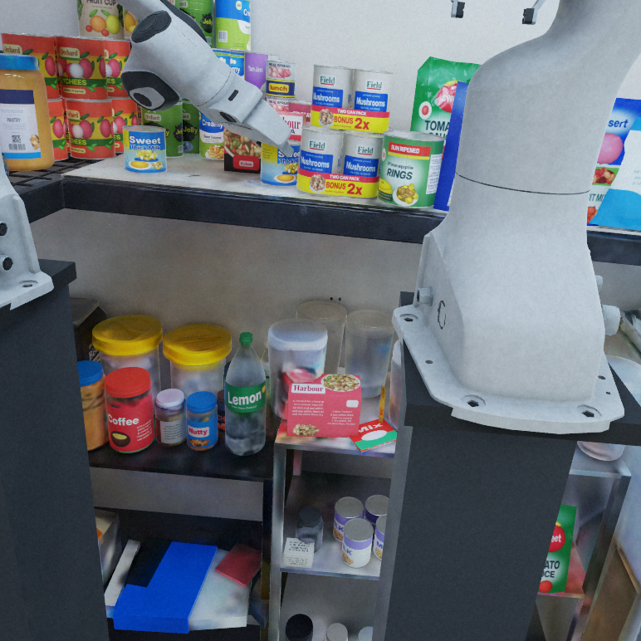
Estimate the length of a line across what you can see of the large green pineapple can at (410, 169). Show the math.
Actual span ≈ 10.5 cm
Edges: (380, 166), (440, 172)
Span in pixels = sqrt((440 - 380)^2 + (172 - 166)^2) = 60 px
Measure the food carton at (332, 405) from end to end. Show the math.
Actual span ≈ 16.1 cm
Edges: (287, 404), (361, 406)
Span in pixels = sqrt((361 - 287)^2 + (406 - 404)^2) = 74 px
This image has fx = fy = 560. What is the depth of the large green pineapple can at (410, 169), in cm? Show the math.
Distance = focal length * actual span / span in pixels = 560 * 10.5 / 60 = 98.0 cm
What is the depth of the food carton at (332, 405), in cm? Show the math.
Distance = focal length * actual span / span in pixels = 560 * 16.1 / 74 = 121.8 cm
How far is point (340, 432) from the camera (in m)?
1.264
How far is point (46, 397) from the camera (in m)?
0.565
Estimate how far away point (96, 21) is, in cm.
118.3
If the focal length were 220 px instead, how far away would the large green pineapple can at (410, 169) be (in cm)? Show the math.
Distance = focal length * actual span / span in pixels = 220 * 10.5 / 60 = 38.5 cm
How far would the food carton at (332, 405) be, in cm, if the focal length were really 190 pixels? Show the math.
Distance = focal length * actual span / span in pixels = 190 * 16.1 / 74 = 41.3 cm
